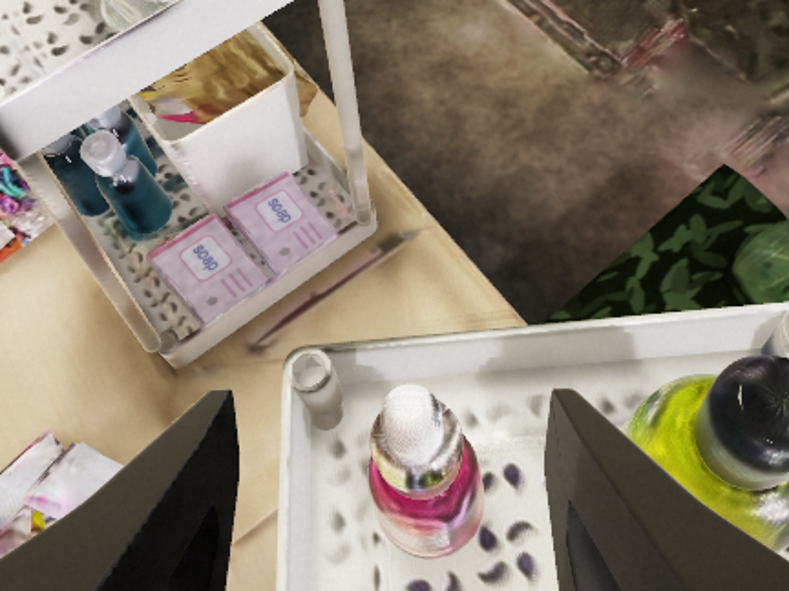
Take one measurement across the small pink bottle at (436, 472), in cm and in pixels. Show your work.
Real size ≈ 3.1 cm
Edges: (367, 472), (482, 472)
Size in pixels = 482 - 367 = 115 px
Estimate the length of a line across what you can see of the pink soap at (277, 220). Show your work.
Real size ≈ 5.2 cm
Edges: (248, 243), (308, 196)
Size in pixels = √((308 - 248)² + (243 - 196)²) = 76 px
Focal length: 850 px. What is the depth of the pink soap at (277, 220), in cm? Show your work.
Distance = focal length × real size / size in pixels = 850 × 5.2 / 76 = 58.2 cm
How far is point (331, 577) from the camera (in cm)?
25.5
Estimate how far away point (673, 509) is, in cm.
7.7
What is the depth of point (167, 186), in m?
0.626
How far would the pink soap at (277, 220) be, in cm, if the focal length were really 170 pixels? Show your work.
Distance = focal length × real size / size in pixels = 170 × 5.2 / 76 = 11.6 cm
